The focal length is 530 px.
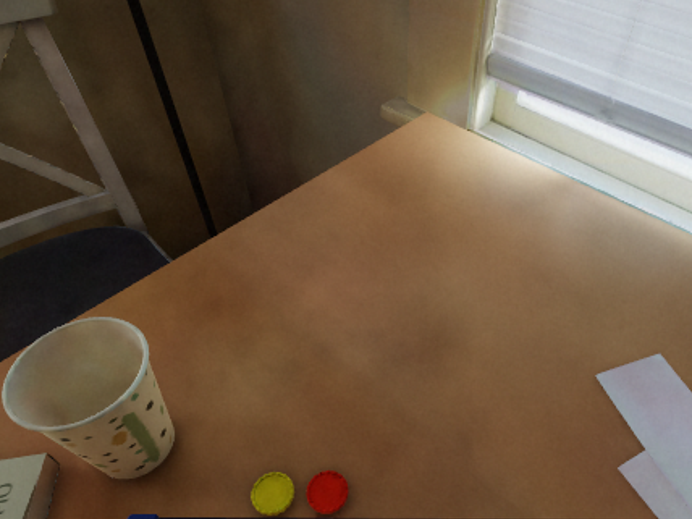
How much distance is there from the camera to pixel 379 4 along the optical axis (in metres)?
0.830

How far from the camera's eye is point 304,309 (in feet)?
1.766

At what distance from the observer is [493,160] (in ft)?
2.295

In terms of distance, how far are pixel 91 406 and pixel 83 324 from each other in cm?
8.0

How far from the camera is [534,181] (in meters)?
0.663

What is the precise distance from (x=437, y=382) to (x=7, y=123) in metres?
1.022

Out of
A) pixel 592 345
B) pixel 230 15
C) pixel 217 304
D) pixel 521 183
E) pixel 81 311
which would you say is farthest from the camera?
pixel 230 15

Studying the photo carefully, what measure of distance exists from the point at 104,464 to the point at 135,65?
3.293ft

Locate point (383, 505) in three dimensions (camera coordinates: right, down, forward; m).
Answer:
(0.030, 0.187, 0.392)

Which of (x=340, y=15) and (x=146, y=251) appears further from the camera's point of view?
(x=146, y=251)

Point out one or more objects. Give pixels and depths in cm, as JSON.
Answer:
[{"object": "white paper", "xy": [663, 411], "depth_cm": 42.2}, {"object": "chair", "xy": [16, 317], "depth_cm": 89.7}, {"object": "paper cup", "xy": [99, 362], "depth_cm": 42.5}]

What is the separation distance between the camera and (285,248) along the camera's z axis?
1.983ft

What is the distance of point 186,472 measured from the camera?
42.6 centimetres

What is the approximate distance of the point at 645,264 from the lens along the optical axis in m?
0.549

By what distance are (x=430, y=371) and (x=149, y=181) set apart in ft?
3.512

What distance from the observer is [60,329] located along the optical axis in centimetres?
39.6

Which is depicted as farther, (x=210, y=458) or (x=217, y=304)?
(x=217, y=304)

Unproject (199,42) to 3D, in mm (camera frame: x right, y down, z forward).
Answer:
(-313, -472, 1263)
